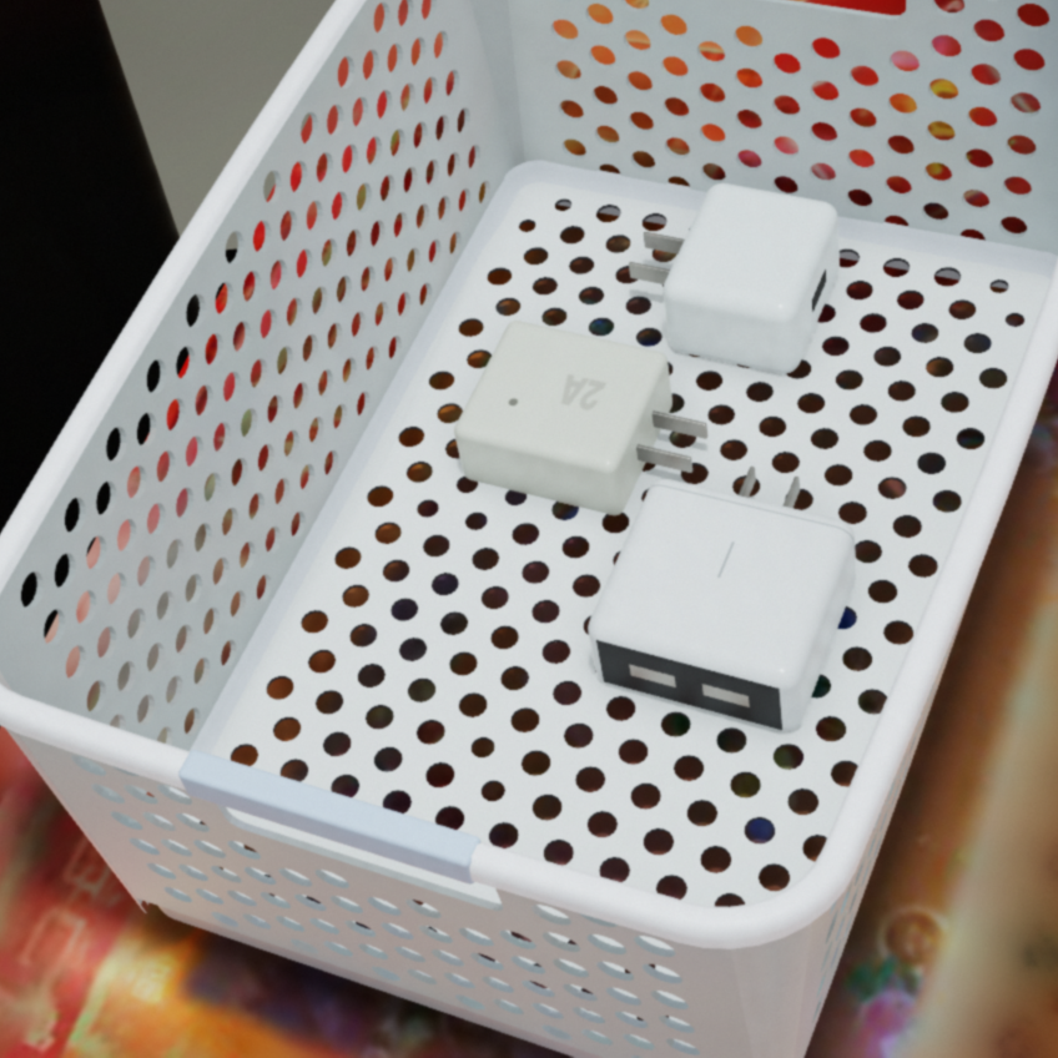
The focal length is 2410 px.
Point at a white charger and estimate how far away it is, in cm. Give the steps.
Pixel: (759, 287)
Endpoints: (714, 359), (750, 188)
Span in pixels = sqrt((750 - 714)^2 + (359 - 188)^2) = 175 px
True span ≈ 5.2 cm
Depth = focal length * true span / span in pixels = 2410 * 5.2 / 175 = 71.6 cm
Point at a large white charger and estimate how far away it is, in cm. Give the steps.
Pixel: (760, 628)
Endpoints: (621, 549), (836, 631)
Span in pixels = sqrt((836 - 621)^2 + (631 - 549)^2) = 230 px
True span ≈ 6.0 cm
Depth = focal length * true span / span in pixels = 2410 * 6.0 / 230 = 62.9 cm
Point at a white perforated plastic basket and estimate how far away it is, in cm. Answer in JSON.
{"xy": [755, 981], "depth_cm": 49.6}
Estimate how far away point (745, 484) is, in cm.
65.7
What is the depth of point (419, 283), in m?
0.725
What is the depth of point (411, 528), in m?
0.688
